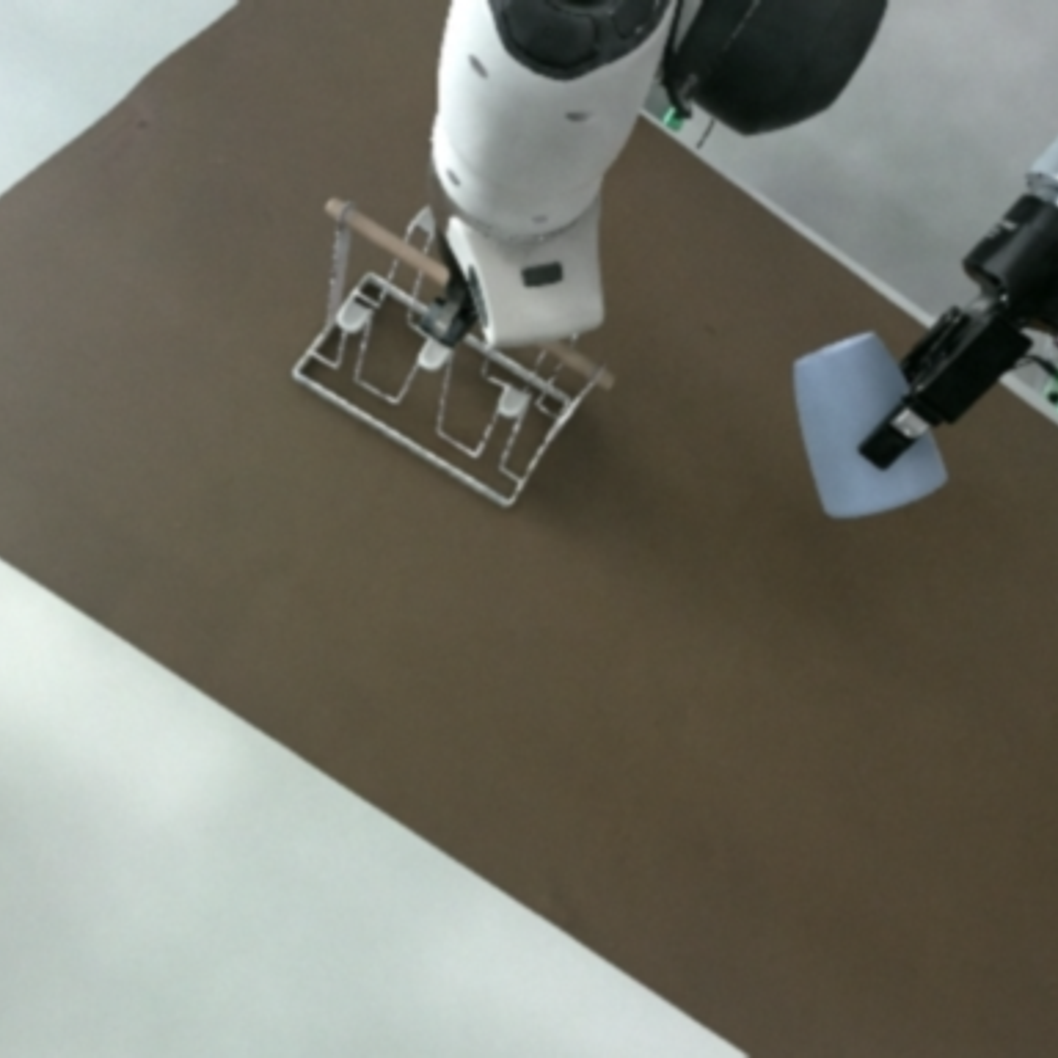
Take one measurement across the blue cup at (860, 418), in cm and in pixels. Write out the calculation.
Real span ≈ 11.0 cm
Opposite edges: (836, 344), (891, 509)
Apparent span = √((891 − 836)² + (509 − 344)²) = 174 px
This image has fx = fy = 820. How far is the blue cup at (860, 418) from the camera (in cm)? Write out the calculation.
Depth = focal length × real span / apparent span = 820 × 11.0 / 174 = 51.8 cm
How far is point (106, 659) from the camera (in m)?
0.637
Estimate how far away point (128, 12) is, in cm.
80.9
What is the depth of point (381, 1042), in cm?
61.3
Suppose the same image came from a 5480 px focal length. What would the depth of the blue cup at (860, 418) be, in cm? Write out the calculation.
Depth = focal length × real span / apparent span = 5480 × 11.0 / 174 = 346.4 cm
